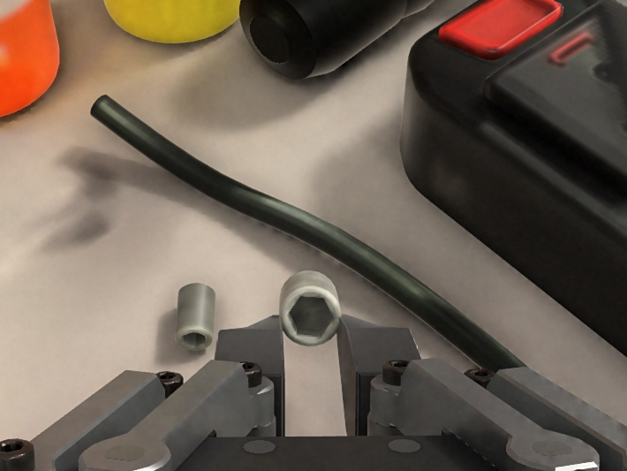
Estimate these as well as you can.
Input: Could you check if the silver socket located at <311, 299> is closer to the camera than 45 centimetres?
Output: Yep.
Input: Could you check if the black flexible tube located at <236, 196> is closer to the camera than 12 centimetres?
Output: Nope.
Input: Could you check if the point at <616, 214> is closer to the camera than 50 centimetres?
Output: Yep.
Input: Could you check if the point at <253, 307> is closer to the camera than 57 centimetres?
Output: Yep.
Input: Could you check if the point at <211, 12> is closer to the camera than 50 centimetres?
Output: Yep.
